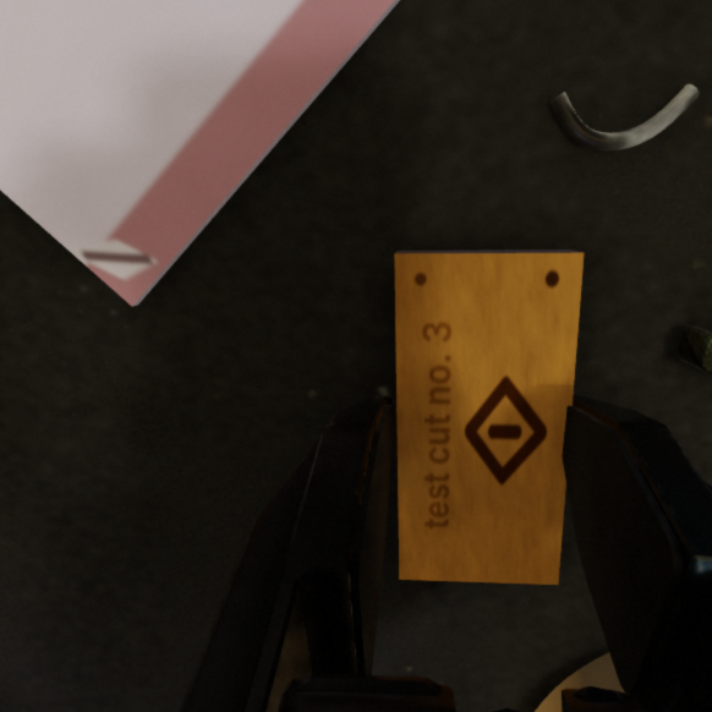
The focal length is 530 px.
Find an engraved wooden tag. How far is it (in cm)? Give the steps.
Position in the image: (458, 475)
Edges: (396, 417), (566, 417)
Span in pixels = 566 - 396 = 170 px
True span ~ 3.2 cm
Depth = focal length * true span / span in pixels = 530 * 3.2 / 170 = 10.0 cm
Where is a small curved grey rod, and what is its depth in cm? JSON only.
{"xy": [612, 144], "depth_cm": 10.0}
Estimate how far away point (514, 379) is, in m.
0.099
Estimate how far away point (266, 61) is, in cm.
9.8
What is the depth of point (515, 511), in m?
0.106
